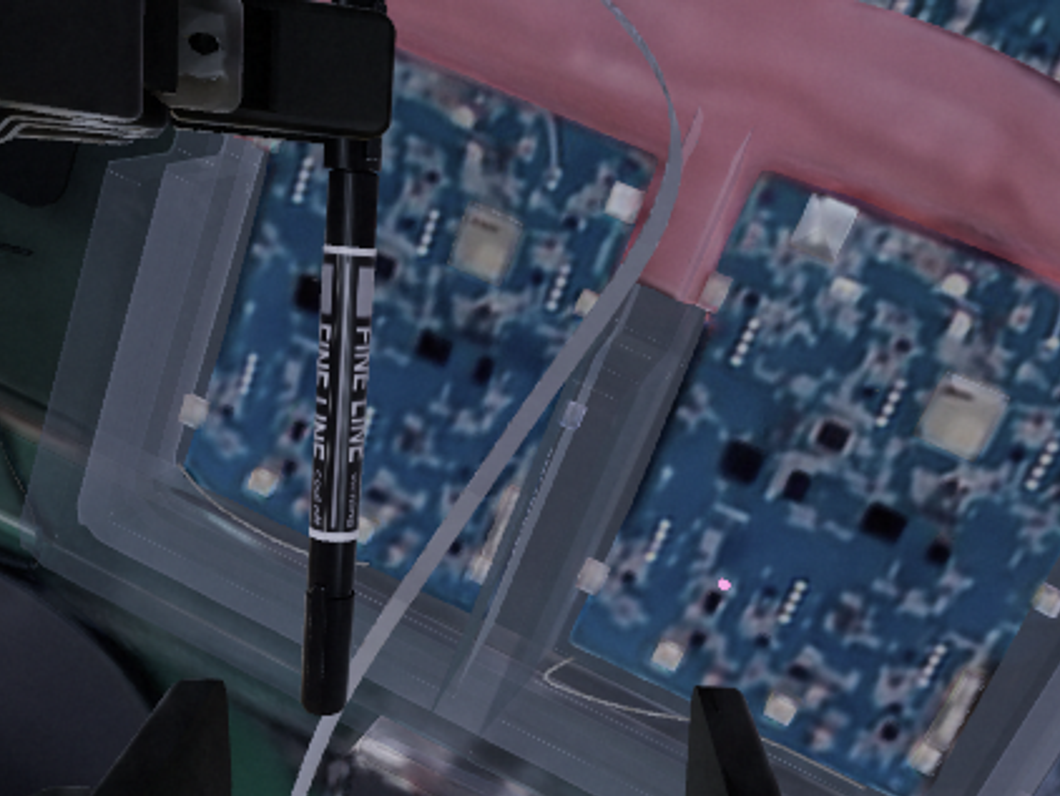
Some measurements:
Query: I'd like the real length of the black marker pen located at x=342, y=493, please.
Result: 10.8 cm
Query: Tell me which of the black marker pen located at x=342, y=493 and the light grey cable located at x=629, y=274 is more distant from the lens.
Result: the light grey cable
